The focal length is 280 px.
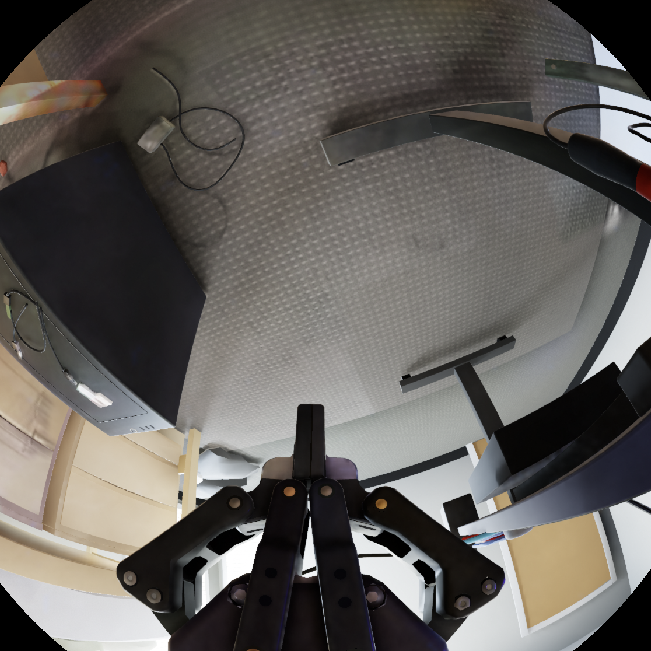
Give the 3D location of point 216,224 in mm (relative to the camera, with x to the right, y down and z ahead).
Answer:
(-292, -272, 678)

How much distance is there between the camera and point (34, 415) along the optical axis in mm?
560

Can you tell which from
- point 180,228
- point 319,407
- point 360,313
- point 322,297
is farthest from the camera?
point 360,313

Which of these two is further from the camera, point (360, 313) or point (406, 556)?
point (360, 313)

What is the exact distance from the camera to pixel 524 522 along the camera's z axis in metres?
0.091

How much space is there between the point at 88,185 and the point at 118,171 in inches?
4.95

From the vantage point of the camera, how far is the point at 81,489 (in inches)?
25.23

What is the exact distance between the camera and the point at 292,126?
53.9cm

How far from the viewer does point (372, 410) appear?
4.815ft

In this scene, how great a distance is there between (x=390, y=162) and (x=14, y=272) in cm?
80.4

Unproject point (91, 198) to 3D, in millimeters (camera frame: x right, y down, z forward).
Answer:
(-438, -246, 356)

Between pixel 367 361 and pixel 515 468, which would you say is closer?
pixel 515 468

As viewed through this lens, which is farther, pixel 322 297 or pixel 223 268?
pixel 322 297

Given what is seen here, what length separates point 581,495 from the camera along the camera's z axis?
47 millimetres

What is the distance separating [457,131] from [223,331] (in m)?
0.903

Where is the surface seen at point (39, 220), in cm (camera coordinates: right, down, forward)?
(-42.3, -16.3, 23.7)

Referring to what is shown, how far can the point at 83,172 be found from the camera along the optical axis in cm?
33.0

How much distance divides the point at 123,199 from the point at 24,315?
338mm

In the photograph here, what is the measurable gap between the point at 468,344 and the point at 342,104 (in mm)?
1106

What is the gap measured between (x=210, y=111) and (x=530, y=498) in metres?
0.780

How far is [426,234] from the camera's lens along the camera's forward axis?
2.583 ft

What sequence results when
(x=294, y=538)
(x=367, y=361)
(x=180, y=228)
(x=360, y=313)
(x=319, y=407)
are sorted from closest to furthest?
(x=294, y=538) → (x=319, y=407) → (x=180, y=228) → (x=360, y=313) → (x=367, y=361)

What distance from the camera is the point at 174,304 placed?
0.613 metres
